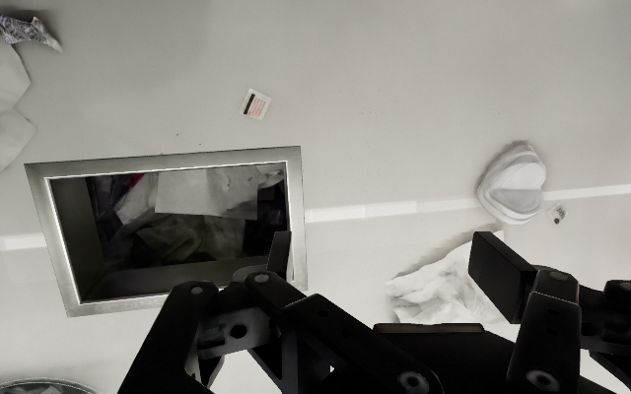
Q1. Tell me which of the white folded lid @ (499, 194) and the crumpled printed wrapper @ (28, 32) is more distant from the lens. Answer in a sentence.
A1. In this photo, of the white folded lid @ (499, 194) and the crumpled printed wrapper @ (28, 32), the more distant one is the white folded lid.

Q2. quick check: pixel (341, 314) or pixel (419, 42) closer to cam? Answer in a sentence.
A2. When pixel (341, 314) and pixel (419, 42) are compared by distance to the camera, the closer is pixel (341, 314).

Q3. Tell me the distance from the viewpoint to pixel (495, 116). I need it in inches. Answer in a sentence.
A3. From the lens, pixel (495, 116) is about 16.8 inches away.

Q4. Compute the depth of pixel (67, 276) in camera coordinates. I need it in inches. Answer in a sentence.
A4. The distance from the camera to pixel (67, 276) is 16.1 inches.

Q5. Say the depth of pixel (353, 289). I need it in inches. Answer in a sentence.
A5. The distance from the camera to pixel (353, 289) is 18.4 inches.

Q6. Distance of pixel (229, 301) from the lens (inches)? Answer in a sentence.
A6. The depth of pixel (229, 301) is 4.3 inches.

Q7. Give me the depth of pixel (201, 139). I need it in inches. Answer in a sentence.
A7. The range from the camera to pixel (201, 139) is 15.3 inches.

